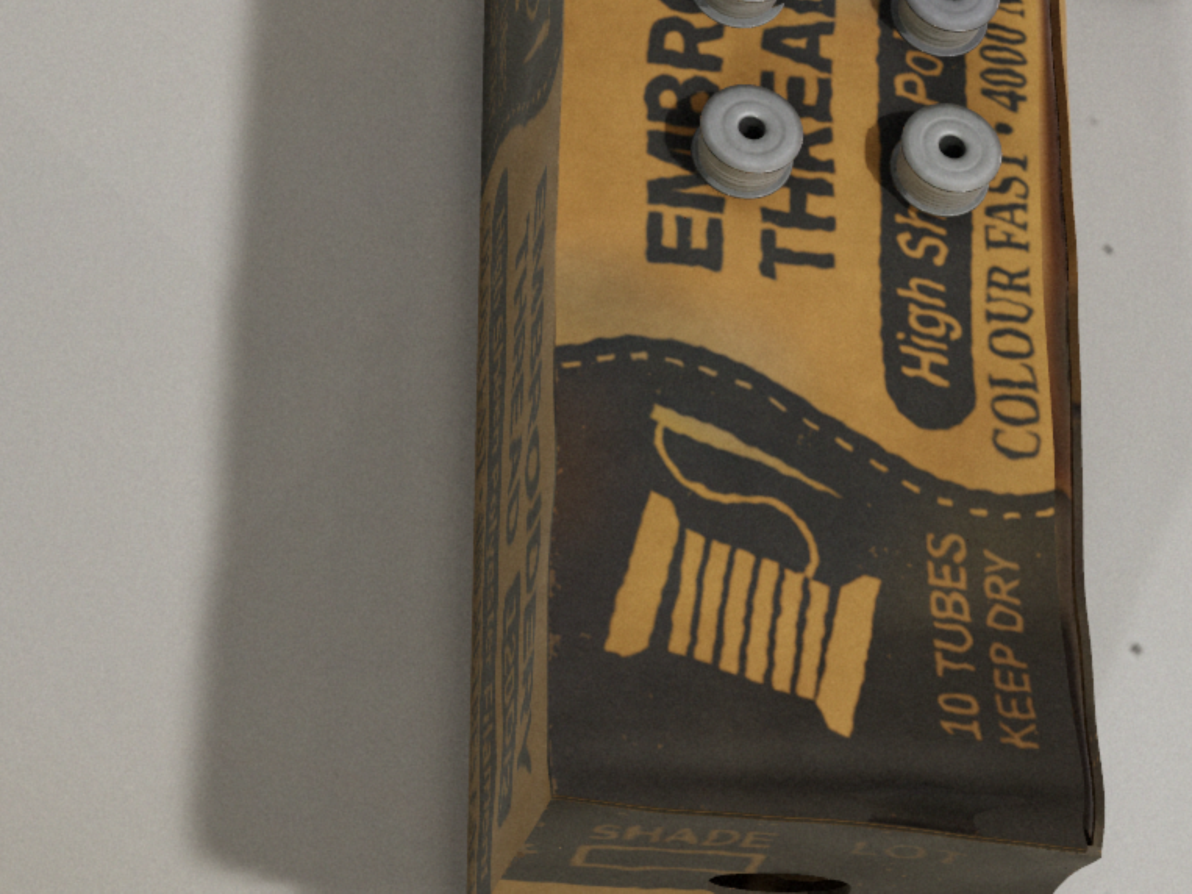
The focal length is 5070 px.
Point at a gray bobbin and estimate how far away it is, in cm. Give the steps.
Location: (947, 153)
Opposite edges: (920, 210), (970, 109)
Size in the image = sqrt((970 - 920)^2 + (210 - 109)^2) = 113 px
Actual size ≈ 2.4 cm
Depth = focal length * actual size / size in the image = 5070 * 2.4 / 113 = 107.7 cm
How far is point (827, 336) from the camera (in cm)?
105.3
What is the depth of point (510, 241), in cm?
112.0
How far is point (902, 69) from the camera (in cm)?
109.0
